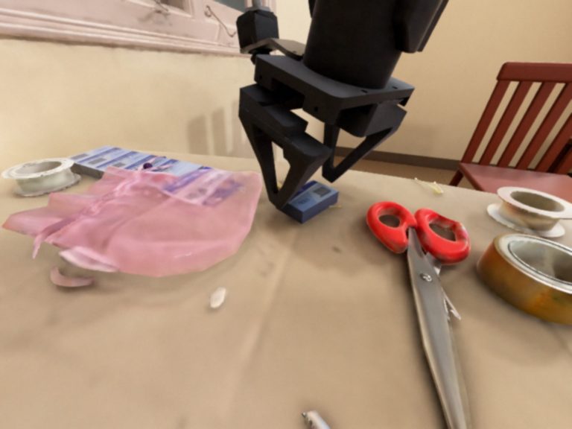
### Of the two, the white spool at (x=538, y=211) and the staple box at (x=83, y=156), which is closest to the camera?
the white spool

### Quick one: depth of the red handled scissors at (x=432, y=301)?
12.3 cm

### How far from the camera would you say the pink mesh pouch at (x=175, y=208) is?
17.6 cm

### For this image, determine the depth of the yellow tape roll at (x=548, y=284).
11.5 cm

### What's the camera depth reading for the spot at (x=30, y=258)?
15.4 cm

